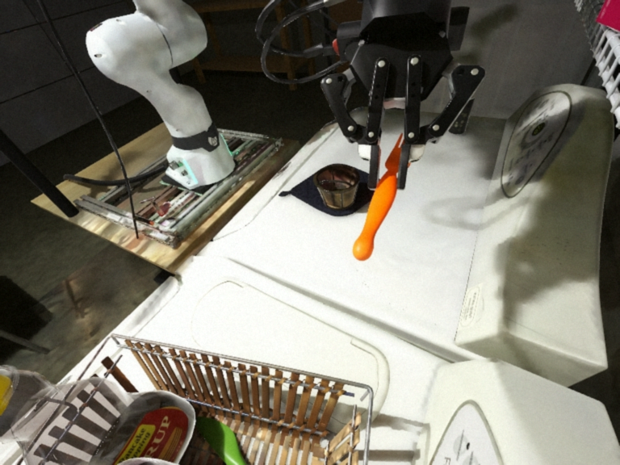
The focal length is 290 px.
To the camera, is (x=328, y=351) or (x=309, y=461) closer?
(x=309, y=461)

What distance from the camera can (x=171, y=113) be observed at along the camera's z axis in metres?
0.674

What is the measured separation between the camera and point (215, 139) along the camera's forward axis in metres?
0.762

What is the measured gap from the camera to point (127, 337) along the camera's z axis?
35.1 cm

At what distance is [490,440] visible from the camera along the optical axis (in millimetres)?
238

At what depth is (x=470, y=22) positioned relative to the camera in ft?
4.950

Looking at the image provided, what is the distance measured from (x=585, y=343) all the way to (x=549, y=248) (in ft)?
0.435

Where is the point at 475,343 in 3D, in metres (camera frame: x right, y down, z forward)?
(0.208, 0.140, 0.361)

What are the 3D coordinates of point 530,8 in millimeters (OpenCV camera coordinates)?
(1042, -1057, 1350)

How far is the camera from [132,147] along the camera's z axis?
1182 millimetres

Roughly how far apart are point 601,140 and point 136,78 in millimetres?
825

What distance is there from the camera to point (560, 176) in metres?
0.426

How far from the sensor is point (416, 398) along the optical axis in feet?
1.139

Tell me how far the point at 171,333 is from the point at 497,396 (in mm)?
435

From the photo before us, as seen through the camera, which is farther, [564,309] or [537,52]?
[537,52]

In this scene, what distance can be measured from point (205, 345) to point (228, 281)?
0.381ft
